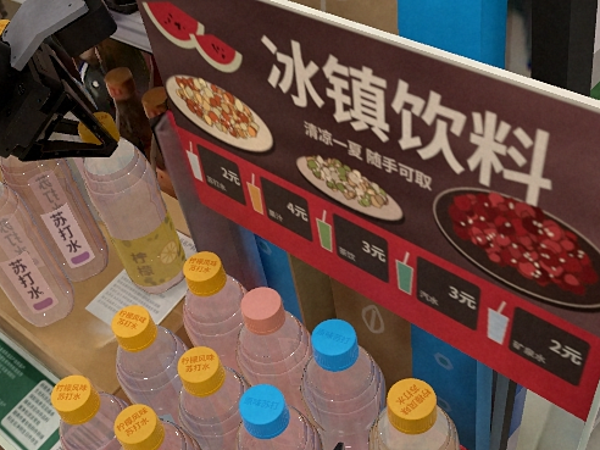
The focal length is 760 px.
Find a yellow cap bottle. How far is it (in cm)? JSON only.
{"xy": [138, 218], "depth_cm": 66.7}
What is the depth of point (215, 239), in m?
0.663
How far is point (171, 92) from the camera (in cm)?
52.7
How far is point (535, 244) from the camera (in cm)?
36.8
